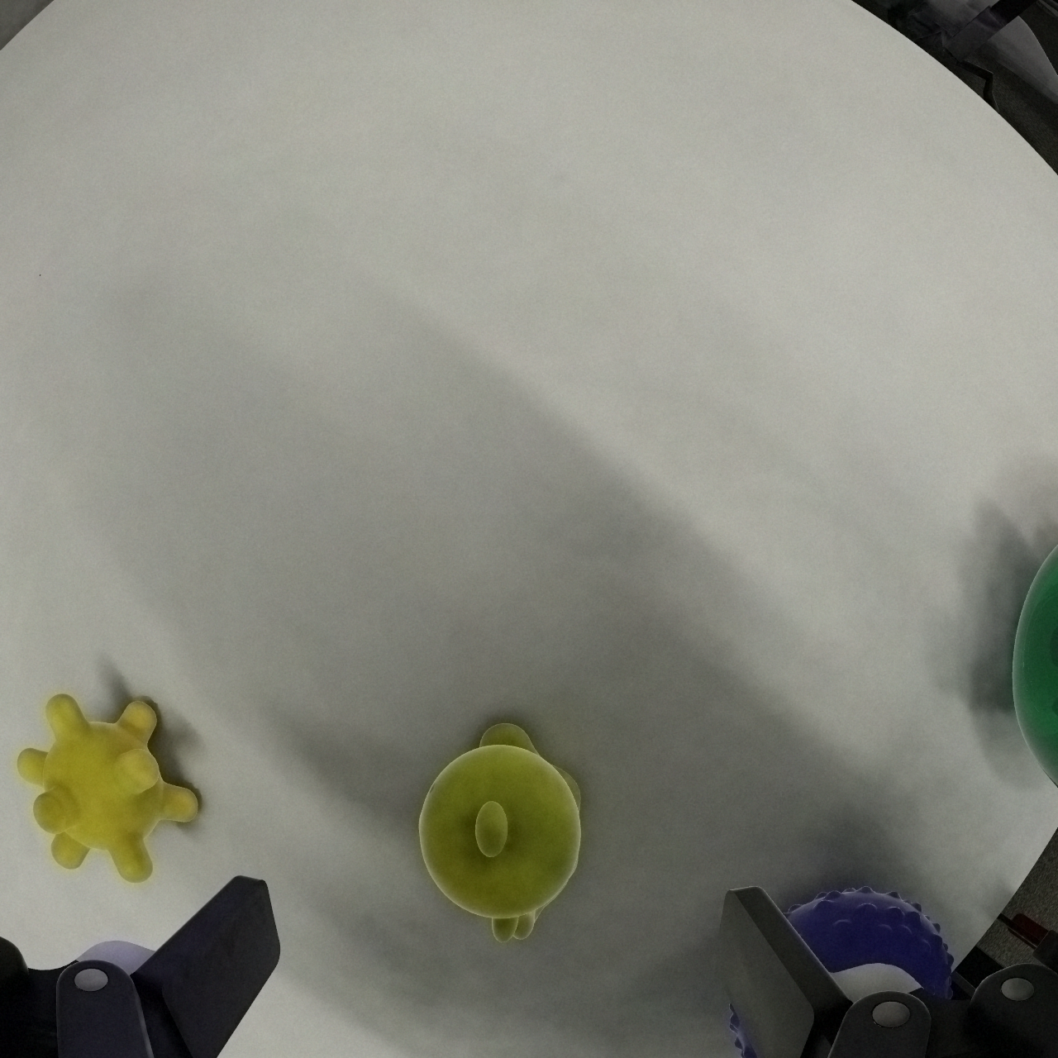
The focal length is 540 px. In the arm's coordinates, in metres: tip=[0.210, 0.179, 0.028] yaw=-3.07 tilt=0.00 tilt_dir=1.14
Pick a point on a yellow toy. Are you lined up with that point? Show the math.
Yellow toy: pixel (523, 836)
Where the gripper would land: (498, 895)
Offset right in the picture ≈ 0.005 m
Offset up in the picture ≈ 0.014 m
Picture right, in the arm's axes = (cos(yaw), sin(yaw)) = (cos(-3.07), sin(-3.07)) = (-0.997, -0.072)
Picture up, in the arm's axes = (-sin(yaw), cos(yaw)) = (0.072, -0.997)
Move = offset right × picture right + offset up × picture up = 0.005 × (-0.997, -0.072) + 0.014 × (0.072, -0.997) = (-0.004, -0.014) m
Target = tip + move = (0.210, 0.179) + (-0.004, -0.014) = (0.206, 0.165) m
Length of the move = √((-0.004)² + (-0.014)²) = 0.015 m
Lined up (within 0.02 m)? 0.015 < 0.02, so yes
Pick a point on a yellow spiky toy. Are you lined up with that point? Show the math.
Yellow spiky toy: pixel (121, 778)
Where the gripper would land: (498, 895)
Offset right in the picture ≈ -0.130 m
Offset up in the picture ≈ -0.003 m
Picture right, in the arm's axes = (cos(yaw), sin(yaw)) = (cos(-3.07), sin(-3.07)) = (-0.997, -0.072)
Picture up, in the arm's axes = (-sin(yaw), cos(yaw)) = (0.072, -0.997)
Move = offset right × picture right + offset up × picture up = -0.130 × (-0.997, -0.072) + (-0.003) × (0.072, -0.997) = (0.129, 0.012) m
Target = tip + move = (0.210, 0.179) + (0.129, 0.012) = (0.339, 0.191) m
Length of the move = √(0.129² + 0.012²) = 0.130 m
Lined up (within 0.02 m)? 0.130 ≥ 0.02, so no
